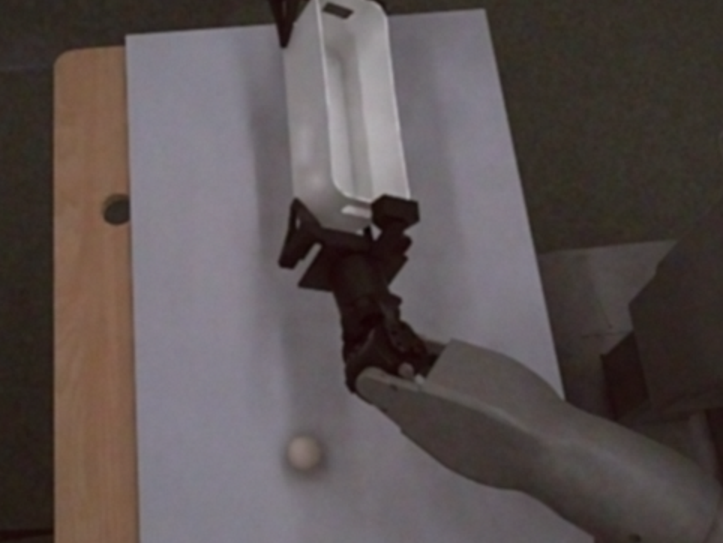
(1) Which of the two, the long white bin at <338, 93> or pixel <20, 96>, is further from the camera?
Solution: pixel <20, 96>
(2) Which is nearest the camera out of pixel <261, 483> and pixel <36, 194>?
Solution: pixel <261, 483>
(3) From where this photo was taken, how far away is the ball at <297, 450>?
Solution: 976 millimeters
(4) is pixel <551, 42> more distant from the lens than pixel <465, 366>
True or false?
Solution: true
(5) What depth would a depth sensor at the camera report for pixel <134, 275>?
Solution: 1088 millimeters
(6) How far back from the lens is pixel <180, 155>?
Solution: 1150 millimeters
